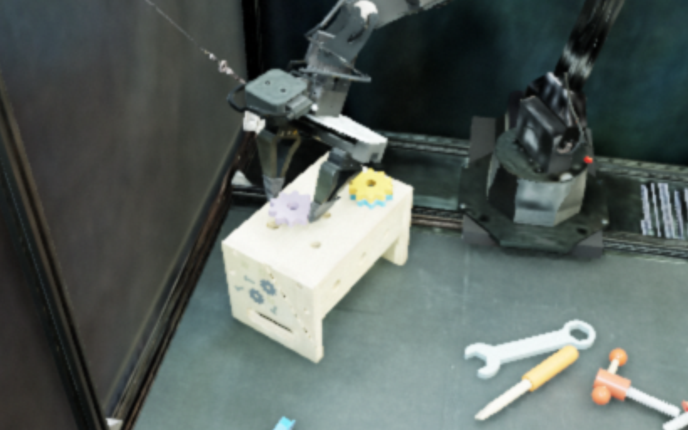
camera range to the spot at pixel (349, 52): 81 centimetres
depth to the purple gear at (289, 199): 90 centimetres
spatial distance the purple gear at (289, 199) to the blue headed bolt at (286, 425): 24 centimetres
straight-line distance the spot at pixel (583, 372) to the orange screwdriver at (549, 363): 5 centimetres
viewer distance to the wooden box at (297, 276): 87 centimetres
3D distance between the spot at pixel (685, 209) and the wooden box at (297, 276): 62 centimetres
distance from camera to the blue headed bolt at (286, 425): 84 centimetres
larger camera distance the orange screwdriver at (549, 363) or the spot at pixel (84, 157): the orange screwdriver at (549, 363)
